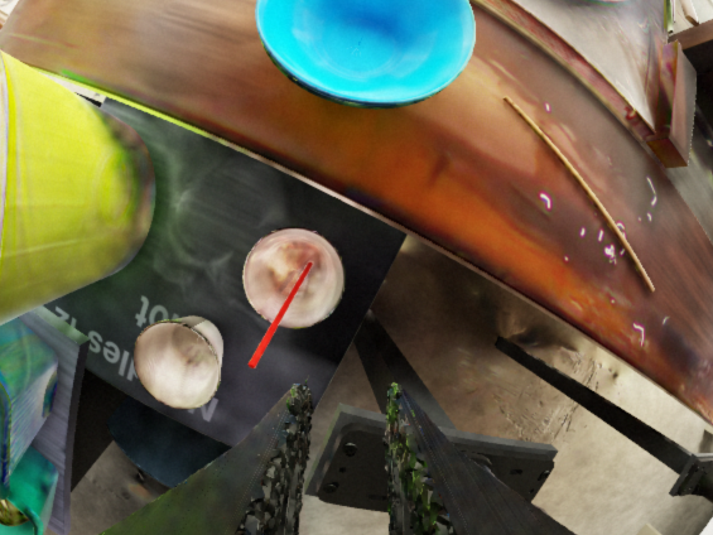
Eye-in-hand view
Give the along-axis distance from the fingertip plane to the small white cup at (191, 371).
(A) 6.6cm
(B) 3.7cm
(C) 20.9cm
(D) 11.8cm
(C) 20.9cm
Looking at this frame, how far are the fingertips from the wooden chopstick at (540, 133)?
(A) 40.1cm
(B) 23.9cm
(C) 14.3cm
(B) 23.9cm
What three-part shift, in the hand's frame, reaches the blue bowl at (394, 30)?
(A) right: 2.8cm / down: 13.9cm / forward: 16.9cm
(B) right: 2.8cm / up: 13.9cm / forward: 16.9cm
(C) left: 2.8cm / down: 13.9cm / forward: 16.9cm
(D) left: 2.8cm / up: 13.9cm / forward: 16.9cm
(B) right: 2.8cm / up: 13.9cm / forward: 16.9cm
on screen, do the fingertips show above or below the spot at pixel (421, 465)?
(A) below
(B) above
(B) above
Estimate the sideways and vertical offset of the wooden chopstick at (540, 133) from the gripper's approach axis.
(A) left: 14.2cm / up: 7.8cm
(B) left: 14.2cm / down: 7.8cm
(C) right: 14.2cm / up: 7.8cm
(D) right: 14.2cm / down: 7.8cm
(C) right: 14.2cm / up: 7.8cm
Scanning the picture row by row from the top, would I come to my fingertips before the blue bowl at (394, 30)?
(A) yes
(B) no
(B) no
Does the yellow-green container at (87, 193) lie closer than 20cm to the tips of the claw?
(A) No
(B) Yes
(A) No
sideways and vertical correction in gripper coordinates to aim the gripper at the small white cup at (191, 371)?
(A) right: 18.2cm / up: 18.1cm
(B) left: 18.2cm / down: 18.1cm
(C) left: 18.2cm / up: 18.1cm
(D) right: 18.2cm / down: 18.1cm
(B) left: 18.2cm / down: 18.1cm
